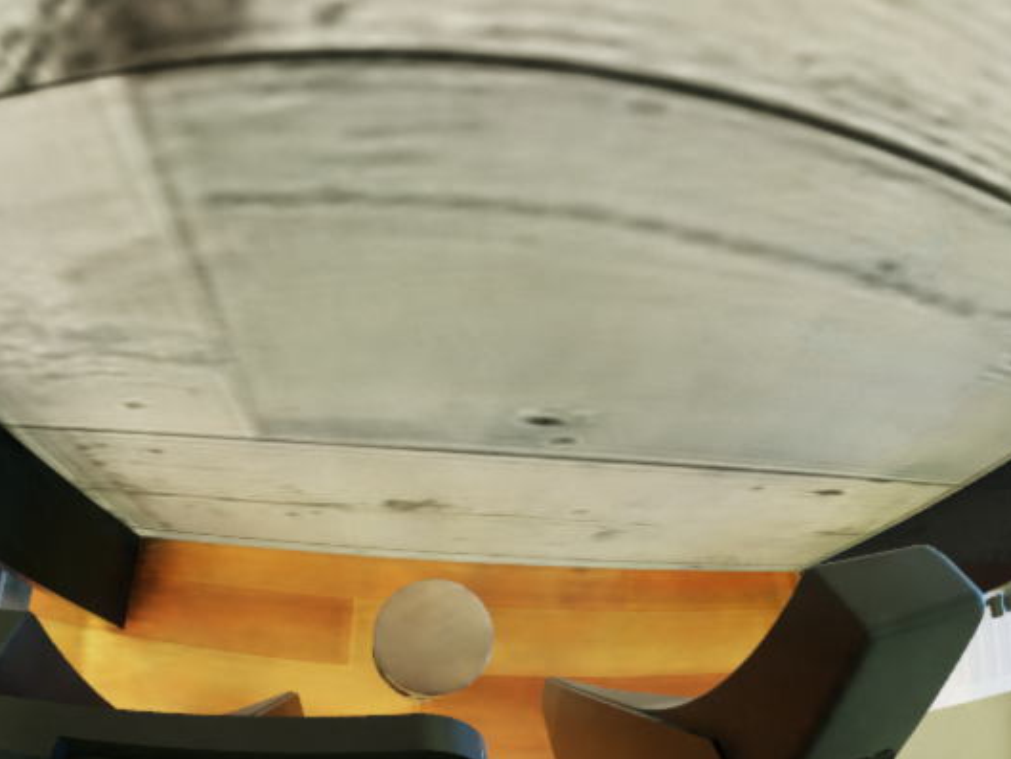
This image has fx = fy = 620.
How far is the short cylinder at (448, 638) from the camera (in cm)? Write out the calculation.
Actual span ~ 2.8 cm
Edge pixels: (372, 638), (493, 638)
Span in pixels = 493 - 372 = 121 px
Distance from the camera = focal length * actual span / span in pixels = 620 * 2.8 / 121 = 14.3 cm
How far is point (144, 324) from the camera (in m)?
0.113
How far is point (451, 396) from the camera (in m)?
0.134
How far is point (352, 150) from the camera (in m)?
0.074
